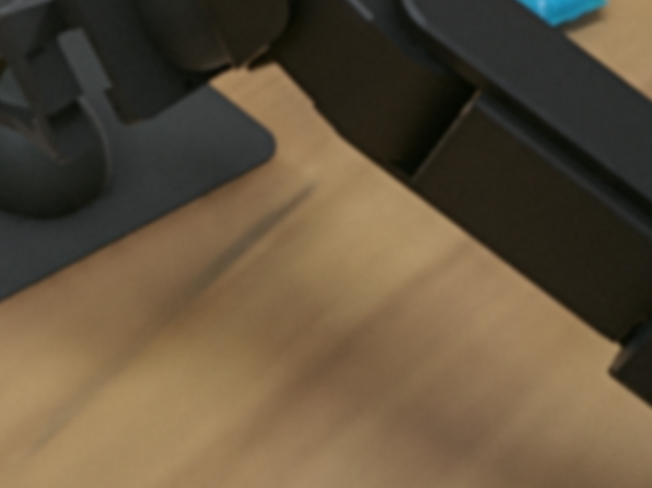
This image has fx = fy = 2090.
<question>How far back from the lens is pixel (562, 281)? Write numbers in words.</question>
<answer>seven hundred ninety-five millimetres</answer>
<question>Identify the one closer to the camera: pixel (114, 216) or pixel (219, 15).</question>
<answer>pixel (219, 15)</answer>
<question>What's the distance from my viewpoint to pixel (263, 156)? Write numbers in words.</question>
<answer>one thousand forty-six millimetres</answer>
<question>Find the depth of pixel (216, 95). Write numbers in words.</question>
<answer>one thousand seventy-seven millimetres</answer>
